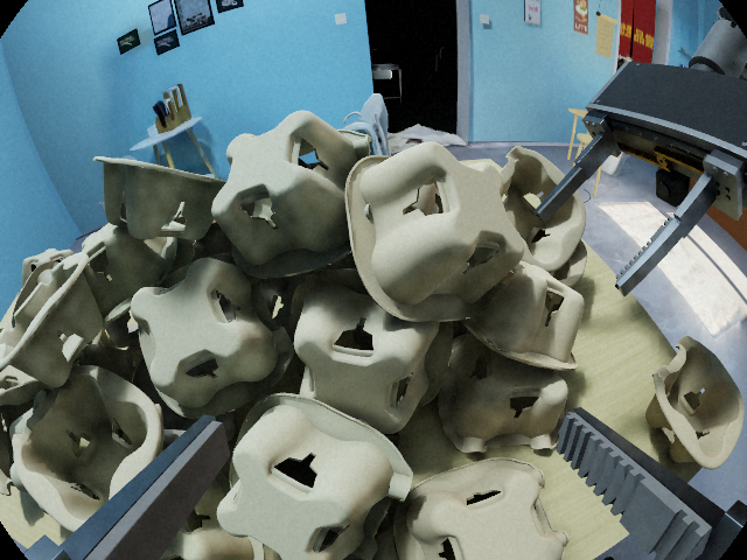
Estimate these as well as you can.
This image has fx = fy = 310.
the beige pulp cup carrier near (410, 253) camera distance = 5.4in
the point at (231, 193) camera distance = 5.9in
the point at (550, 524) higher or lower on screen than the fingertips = lower
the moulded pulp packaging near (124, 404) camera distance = 5.4in
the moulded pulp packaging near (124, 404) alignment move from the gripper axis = 6.4in left, then 1.6in down
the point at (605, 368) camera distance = 8.4in
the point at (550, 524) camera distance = 5.2in
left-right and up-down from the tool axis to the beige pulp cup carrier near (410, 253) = 0.4in right, then 1.9in up
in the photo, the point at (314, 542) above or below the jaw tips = below
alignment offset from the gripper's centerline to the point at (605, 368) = 7.9in right, then 1.9in down
